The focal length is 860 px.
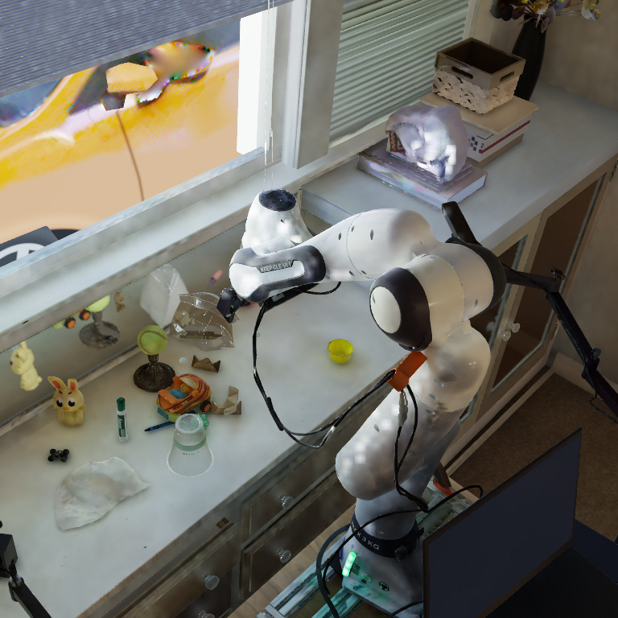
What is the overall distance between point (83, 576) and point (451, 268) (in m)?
0.877

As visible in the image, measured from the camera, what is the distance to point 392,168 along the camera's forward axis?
2216mm

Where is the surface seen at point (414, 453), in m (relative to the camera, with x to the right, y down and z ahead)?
(0.167, 0.228, 1.364)

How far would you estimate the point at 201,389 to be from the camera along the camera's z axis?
185.4 cm

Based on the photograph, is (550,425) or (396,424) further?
(550,425)

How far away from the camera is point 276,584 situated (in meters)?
1.666

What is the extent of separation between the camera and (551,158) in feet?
7.974

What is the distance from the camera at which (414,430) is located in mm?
1292

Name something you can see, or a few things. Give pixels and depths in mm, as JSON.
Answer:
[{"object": "white crumpled sheet", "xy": [105, 487], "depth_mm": 1674}, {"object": "basket", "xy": [486, 66], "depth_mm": 2407}, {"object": "thick book", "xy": [448, 195], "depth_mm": 2142}, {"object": "drawer", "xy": [261, 556], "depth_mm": 2000}, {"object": "tennis ball", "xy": [152, 338], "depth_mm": 1842}, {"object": "clear plastic bag", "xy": [199, 327], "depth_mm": 2000}]

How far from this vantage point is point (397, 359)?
80.83 inches

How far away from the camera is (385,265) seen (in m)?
1.292

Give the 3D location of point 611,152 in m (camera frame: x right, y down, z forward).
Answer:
(0.902, -0.466, 2.573)

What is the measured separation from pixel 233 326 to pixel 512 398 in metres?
1.478

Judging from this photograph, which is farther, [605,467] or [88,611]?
[605,467]

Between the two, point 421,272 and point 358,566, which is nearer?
point 421,272

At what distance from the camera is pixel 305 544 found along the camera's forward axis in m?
2.213

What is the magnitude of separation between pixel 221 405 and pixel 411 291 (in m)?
0.793

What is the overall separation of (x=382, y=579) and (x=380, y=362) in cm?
58.9
